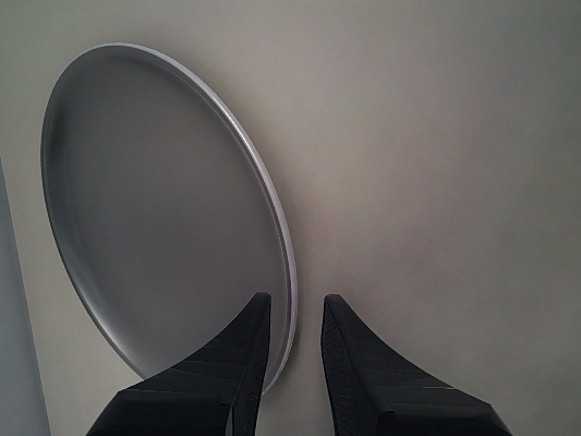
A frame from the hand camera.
Prompt: Taking 200 millimetres as the threshold, is point (210, 186) beyond it from the camera?
(A) Yes
(B) No
Response: B

Prompt: What distance is point (525, 83) from the camera at?
(A) 158 millimetres
(B) 18 millimetres
(C) 37 millimetres
(D) 77 millimetres
Response: D

Prompt: Who's closer to the camera, point (463, 312) or point (4, 314)?
(A) point (4, 314)
(B) point (463, 312)
Response: B

Prompt: How far into the scene is point (171, 327), counting from the camera?
(A) 384 millimetres
(B) 195 millimetres
Response: B

